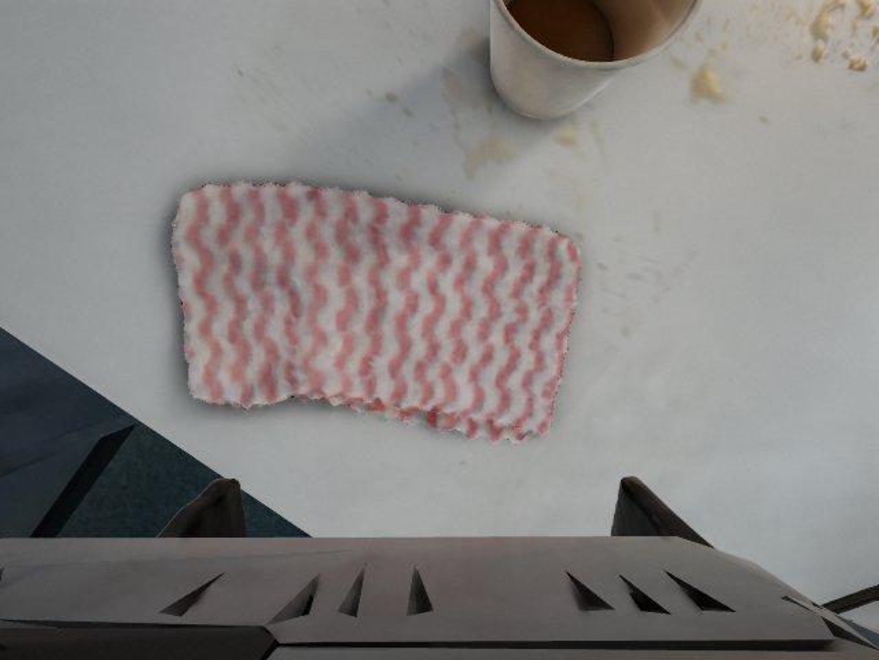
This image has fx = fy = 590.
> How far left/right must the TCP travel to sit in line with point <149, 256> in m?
left: 0.137m
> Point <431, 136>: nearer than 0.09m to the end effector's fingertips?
no
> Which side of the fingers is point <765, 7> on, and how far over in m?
right: 0.159m
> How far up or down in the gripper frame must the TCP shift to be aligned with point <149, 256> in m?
up: 0.025m
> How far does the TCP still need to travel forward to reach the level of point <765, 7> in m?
0.192m
